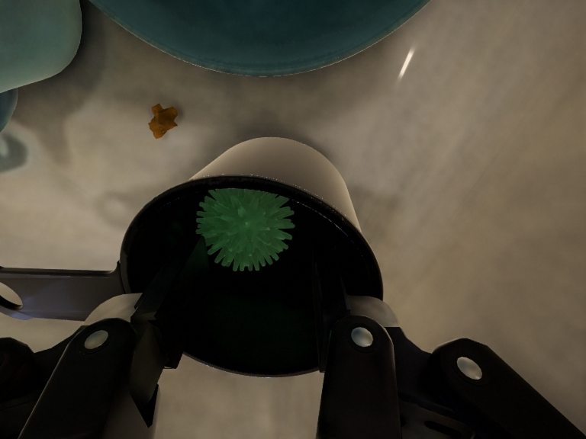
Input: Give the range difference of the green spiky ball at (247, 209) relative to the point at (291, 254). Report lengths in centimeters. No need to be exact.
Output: -4
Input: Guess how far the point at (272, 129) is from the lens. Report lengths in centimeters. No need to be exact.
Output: 14
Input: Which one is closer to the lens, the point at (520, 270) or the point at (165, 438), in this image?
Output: point at (520, 270)
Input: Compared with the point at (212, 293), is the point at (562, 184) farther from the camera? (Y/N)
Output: N
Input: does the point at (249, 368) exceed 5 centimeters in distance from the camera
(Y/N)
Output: Y
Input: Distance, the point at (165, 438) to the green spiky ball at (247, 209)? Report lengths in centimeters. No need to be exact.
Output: 12
